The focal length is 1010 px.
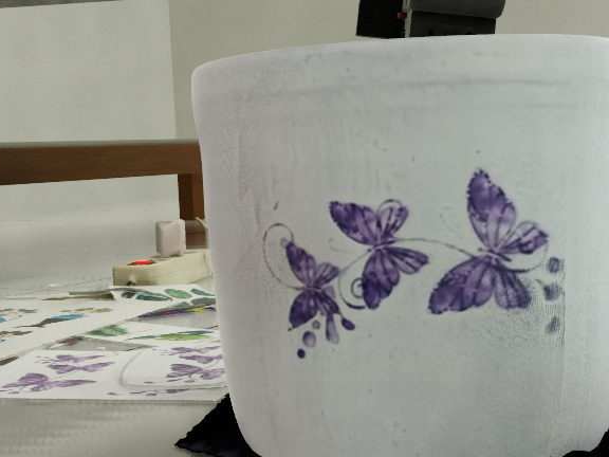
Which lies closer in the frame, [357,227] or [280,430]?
[357,227]

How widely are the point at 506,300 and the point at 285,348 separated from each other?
0.357 feet

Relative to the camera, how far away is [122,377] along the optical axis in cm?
75.7

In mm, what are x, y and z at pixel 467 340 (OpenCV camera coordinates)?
(75, 51, 468)

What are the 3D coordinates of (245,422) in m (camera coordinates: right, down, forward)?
(-0.031, 0.103, 0.540)

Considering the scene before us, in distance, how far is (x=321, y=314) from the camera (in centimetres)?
48.0

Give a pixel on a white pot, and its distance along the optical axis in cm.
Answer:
[425, 317], 46.6 cm

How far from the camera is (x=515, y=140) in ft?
1.516

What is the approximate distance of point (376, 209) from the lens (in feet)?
1.520

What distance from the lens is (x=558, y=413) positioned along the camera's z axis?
1.607 ft

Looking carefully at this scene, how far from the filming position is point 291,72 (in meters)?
0.470

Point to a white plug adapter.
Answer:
[169, 239]

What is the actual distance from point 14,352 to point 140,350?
11.0cm

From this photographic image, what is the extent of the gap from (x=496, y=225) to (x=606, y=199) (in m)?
0.071

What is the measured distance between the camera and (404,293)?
466mm

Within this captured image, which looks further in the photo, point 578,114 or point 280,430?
point 280,430

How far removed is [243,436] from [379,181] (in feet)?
0.594

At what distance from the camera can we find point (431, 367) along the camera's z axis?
46.9cm

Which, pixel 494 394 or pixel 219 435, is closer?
pixel 494 394
